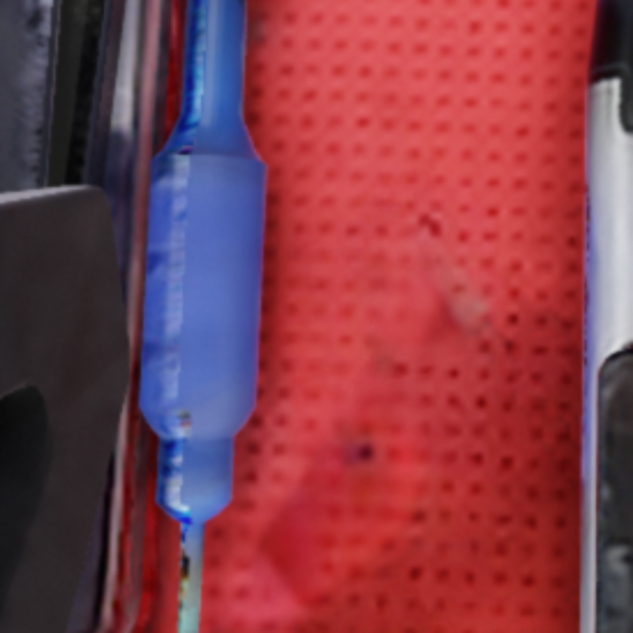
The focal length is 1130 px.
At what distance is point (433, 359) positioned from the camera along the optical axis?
165mm

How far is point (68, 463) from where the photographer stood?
7.0cm

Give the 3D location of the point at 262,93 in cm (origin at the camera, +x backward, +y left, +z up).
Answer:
(-16.9, 0.8, 3.3)

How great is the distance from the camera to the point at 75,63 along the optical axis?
15.5 cm

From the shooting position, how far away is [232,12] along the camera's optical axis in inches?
6.25

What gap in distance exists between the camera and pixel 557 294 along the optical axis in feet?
0.534

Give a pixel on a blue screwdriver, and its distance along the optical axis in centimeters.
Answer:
(222, 185), 15.4 centimeters

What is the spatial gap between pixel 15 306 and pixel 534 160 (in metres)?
0.115

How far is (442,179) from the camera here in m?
0.165

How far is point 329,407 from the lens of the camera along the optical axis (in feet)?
0.546

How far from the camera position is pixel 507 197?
16.4 centimetres

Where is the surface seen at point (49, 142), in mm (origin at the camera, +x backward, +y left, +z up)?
(-154, 35, 23)
